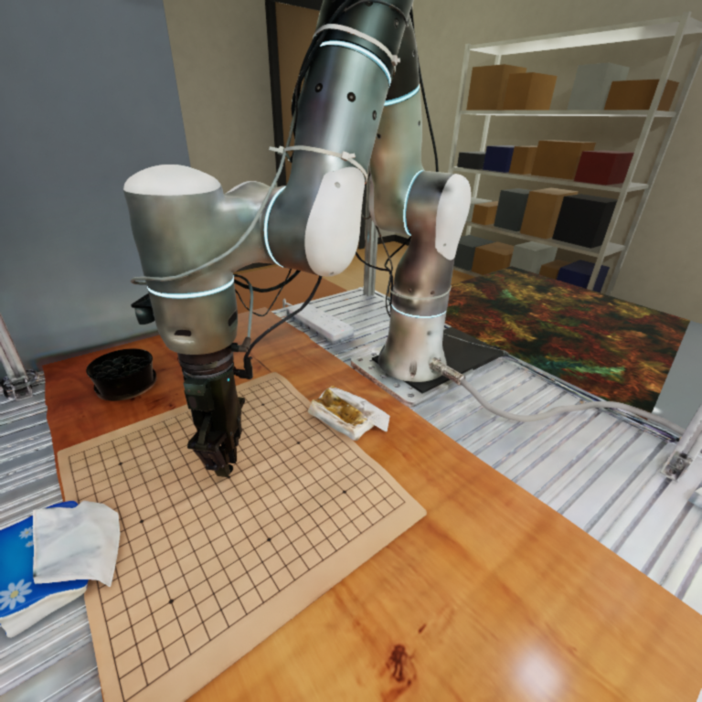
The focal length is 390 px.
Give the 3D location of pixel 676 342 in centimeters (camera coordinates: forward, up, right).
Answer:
(133.8, 3.0, 111.4)

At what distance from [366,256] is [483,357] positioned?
1.798 ft

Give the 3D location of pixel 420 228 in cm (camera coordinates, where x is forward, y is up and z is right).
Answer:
(74.6, 23.2, 13.1)

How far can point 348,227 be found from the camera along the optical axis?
1.513ft

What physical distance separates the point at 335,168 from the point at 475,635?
569 millimetres

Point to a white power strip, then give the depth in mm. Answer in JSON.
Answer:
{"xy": [340, 332], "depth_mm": 1070}

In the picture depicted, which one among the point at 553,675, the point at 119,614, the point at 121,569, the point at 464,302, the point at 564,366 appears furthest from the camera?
the point at 464,302

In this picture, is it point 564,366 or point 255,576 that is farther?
point 564,366

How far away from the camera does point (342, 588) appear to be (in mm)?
512

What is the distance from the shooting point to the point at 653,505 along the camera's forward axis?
63.8 centimetres

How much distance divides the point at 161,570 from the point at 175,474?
168 mm

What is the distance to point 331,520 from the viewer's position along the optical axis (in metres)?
0.589

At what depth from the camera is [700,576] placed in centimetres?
53.8

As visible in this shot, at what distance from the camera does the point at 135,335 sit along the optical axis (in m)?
1.052

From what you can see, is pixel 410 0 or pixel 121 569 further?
pixel 121 569

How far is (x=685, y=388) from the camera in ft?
3.620

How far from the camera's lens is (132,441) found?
2.359 feet

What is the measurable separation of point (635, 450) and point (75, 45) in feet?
4.360
